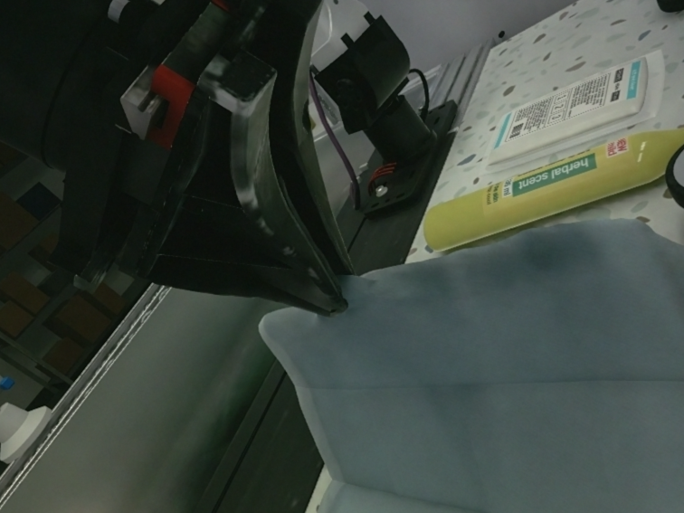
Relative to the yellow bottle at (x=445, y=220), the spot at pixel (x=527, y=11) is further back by 31 centimetres.
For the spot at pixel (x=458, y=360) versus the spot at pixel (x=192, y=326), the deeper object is the spot at pixel (x=192, y=326).
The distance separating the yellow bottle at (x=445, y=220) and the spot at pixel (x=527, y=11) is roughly 48 centimetres.
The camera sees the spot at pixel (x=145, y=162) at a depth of 13 centimetres.
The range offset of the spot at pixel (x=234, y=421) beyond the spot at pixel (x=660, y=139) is 13 centimetres.
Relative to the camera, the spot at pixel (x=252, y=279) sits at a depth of 20 centimetres.
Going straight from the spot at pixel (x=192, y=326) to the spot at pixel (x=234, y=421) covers 26 centimetres.
